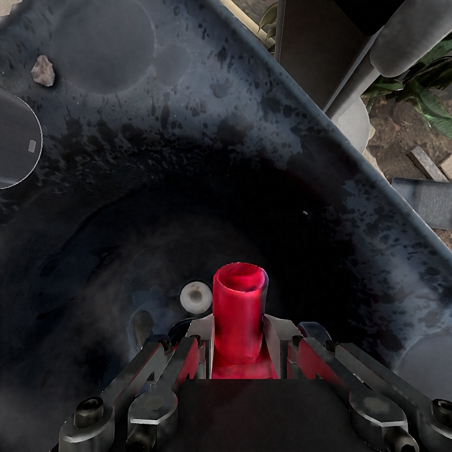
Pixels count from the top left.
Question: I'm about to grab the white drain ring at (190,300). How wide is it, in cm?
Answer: That'd be about 5.9 cm.

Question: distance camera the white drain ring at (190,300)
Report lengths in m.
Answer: Its depth is about 0.406 m.

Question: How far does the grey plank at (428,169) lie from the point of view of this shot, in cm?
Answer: About 125.7 cm.

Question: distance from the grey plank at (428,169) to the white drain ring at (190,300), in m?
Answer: Approximately 1.566 m.

